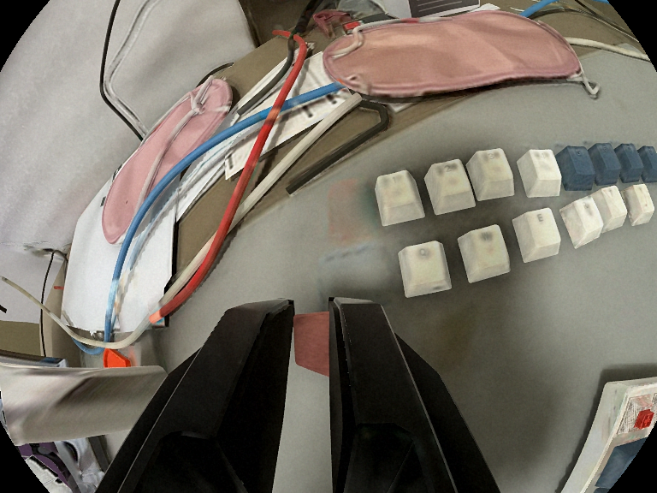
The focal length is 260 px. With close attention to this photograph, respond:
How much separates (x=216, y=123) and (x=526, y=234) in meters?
0.18

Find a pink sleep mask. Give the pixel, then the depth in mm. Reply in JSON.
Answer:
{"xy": [463, 44], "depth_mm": 101}

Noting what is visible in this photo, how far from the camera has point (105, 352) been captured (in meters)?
0.15

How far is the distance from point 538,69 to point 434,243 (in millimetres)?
126

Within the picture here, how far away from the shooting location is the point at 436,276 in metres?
0.08

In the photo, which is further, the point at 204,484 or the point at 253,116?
the point at 253,116

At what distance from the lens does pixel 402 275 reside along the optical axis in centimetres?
9.4

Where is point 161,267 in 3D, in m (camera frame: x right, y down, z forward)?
(-0.110, 0.014, 0.143)

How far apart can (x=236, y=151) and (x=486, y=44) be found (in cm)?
16.7

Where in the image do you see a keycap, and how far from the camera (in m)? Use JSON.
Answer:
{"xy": [444, 199], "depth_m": 0.089}

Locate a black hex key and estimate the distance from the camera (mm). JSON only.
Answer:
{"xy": [373, 106], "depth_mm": 118}

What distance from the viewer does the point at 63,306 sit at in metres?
0.17

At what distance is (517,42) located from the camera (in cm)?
8.9

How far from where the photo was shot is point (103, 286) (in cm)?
16.6

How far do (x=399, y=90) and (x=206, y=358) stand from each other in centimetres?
13.3

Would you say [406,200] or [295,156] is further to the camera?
[295,156]

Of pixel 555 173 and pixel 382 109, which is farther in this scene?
pixel 382 109

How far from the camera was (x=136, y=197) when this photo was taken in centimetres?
15.9

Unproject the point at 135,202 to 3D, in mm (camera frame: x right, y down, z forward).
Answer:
(-150, -34, 158)

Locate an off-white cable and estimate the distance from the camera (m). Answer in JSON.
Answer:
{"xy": [304, 145], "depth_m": 0.124}

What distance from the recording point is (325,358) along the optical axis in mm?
62
